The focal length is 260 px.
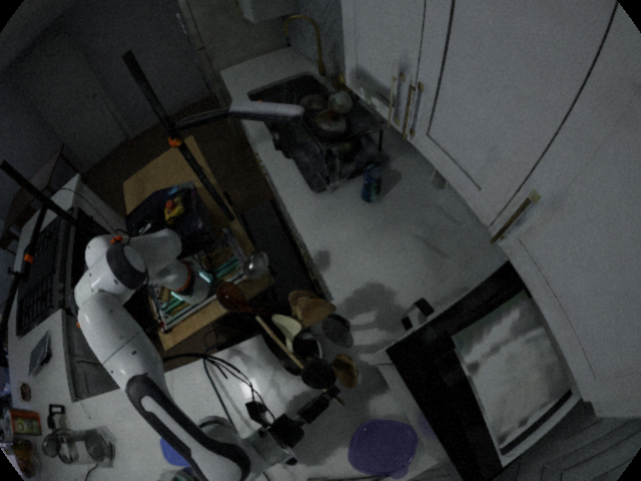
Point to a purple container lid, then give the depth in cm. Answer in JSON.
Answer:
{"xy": [391, 456], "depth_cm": 52.6}

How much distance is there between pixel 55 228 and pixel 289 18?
6.558ft

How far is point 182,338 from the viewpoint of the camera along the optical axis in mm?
977

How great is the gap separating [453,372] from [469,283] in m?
0.494

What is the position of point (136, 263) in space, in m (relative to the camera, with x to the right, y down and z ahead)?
(-0.361, 0.044, 0.429)

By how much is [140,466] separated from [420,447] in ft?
3.267

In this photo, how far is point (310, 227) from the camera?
93.9 cm

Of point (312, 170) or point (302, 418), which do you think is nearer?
point (302, 418)

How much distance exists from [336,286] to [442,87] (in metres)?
0.637

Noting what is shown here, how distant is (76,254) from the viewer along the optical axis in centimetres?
112.3

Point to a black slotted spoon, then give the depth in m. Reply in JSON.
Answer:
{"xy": [321, 383], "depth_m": 0.398}

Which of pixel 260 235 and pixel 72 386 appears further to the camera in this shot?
pixel 260 235

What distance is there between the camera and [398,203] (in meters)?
0.950

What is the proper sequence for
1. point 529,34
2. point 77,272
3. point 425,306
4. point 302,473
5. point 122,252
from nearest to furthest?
point 529,34
point 122,252
point 425,306
point 302,473
point 77,272

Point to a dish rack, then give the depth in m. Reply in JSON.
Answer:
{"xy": [350, 162], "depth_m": 0.873}

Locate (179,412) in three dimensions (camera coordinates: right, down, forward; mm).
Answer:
(-222, 271, 312)

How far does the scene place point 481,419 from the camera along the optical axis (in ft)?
1.061

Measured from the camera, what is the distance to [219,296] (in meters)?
0.623

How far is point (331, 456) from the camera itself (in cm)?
58.6

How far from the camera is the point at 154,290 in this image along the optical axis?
3.437ft
